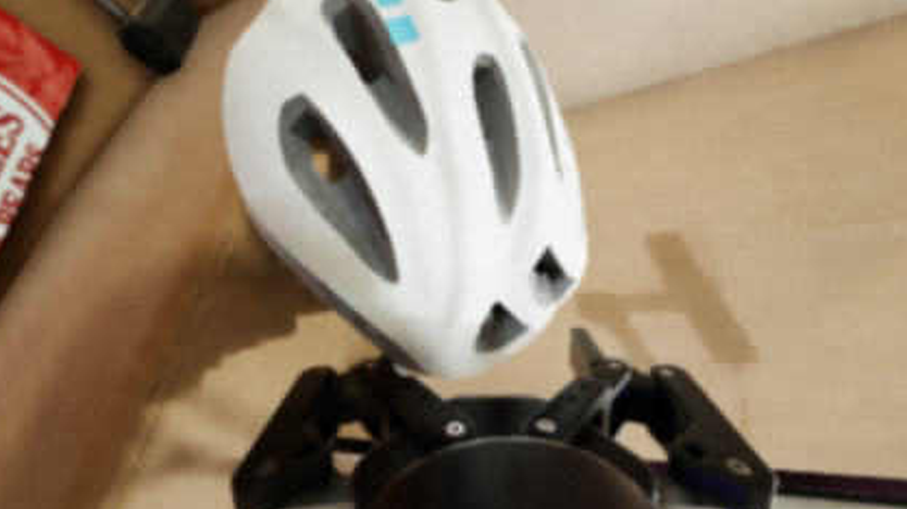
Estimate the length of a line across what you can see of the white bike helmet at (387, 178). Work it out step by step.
Real size ≈ 13.7 cm
Edges: (279, 256), (541, 69)
Size in pixels = sqrt((541 - 279)^2 + (256 - 69)^2) = 322 px
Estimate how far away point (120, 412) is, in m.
0.143
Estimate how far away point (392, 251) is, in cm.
11.7
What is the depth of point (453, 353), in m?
0.141
